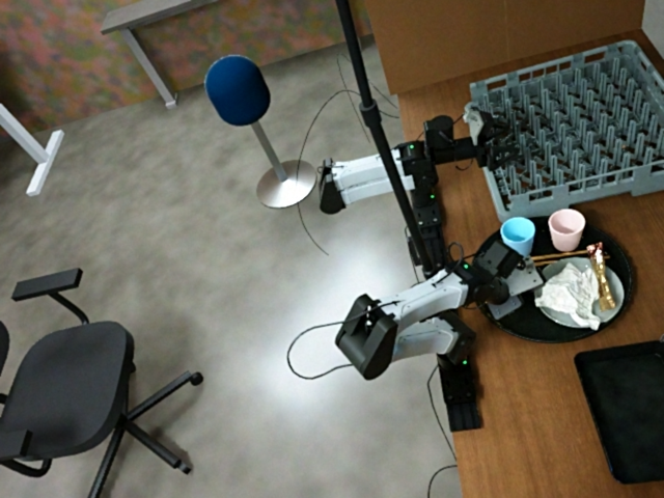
Distance of the grey dishwasher rack at (478, 93) from the lens? In feet, please. 5.6
Distance of the pink cup at (563, 231) from the lens? In feet, please. 4.5
Distance of the white crumpled tissue at (579, 299) from the lens? In feet, please. 4.0
